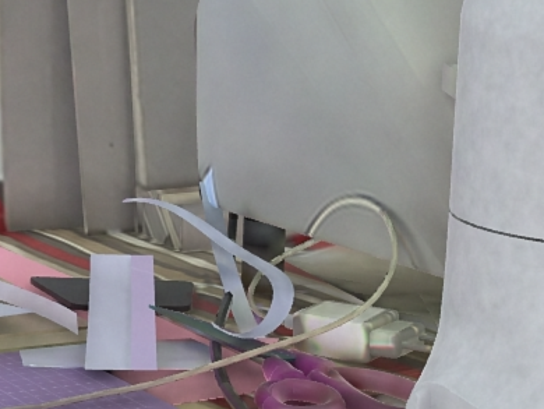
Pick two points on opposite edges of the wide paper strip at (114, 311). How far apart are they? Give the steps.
Real size ≈ 3.5 cm
Edges: (89, 311), (154, 311)
Size in pixels = 154 − 89 = 65 px
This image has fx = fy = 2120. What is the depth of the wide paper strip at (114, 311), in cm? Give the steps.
Depth = focal length × real size ÷ size in pixels = 2120 × 3.5 ÷ 65 = 114.2 cm
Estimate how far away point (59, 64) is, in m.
1.43
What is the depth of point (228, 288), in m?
1.22
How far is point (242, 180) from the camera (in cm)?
124.3
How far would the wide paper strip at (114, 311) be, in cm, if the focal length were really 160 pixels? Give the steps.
Depth = focal length × real size ÷ size in pixels = 160 × 3.5 ÷ 65 = 8.6 cm
